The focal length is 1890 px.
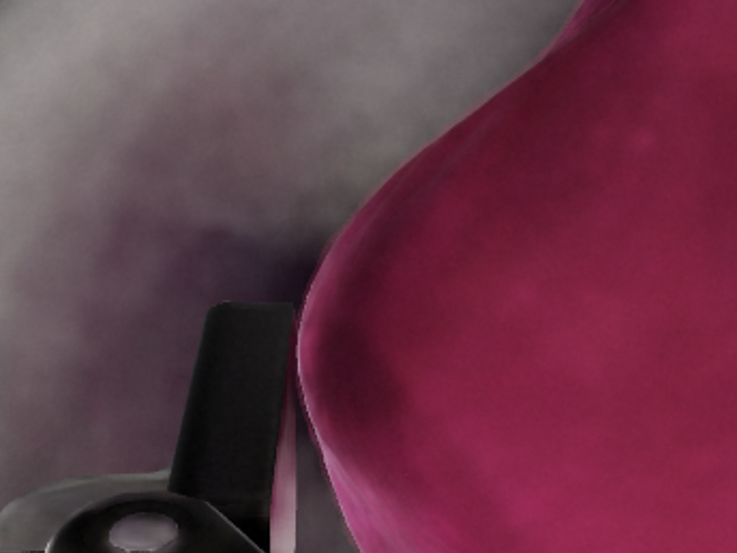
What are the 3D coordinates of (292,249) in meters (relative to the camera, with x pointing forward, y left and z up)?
(0.197, 0.008, 0.003)

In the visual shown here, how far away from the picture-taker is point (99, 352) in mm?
190

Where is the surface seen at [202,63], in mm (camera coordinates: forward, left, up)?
(177, 16, 20)

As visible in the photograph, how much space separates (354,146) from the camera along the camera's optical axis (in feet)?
0.632

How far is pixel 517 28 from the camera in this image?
18.6cm

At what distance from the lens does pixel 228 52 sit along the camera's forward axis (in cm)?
17.8

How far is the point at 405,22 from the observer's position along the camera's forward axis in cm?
18.3

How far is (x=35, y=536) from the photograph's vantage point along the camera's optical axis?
0.125m

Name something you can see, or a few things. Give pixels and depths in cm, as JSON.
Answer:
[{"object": "pink beet toy", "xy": [701, 389], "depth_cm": 15.6}]

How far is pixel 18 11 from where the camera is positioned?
0.507 ft

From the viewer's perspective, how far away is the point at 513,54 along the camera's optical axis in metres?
0.188

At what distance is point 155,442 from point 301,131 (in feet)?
0.117
